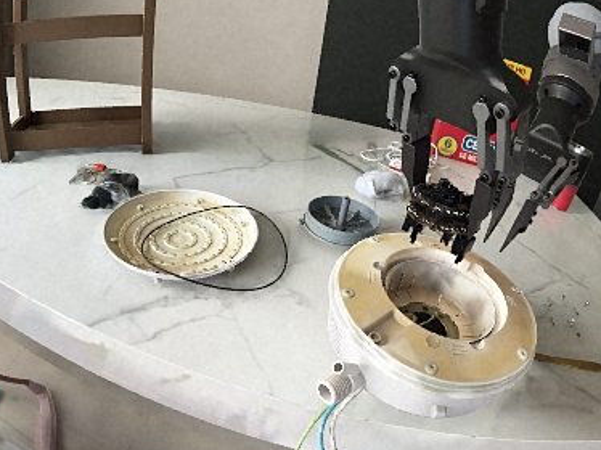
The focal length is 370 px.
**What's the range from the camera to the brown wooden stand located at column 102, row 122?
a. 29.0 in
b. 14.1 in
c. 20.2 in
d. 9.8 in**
a. 29.0 in

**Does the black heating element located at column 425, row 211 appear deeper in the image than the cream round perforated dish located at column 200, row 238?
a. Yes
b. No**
b. No

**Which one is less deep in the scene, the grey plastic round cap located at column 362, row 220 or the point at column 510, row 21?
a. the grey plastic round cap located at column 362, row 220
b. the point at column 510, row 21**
a. the grey plastic round cap located at column 362, row 220

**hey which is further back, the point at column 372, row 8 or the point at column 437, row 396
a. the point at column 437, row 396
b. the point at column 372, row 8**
b. the point at column 372, row 8

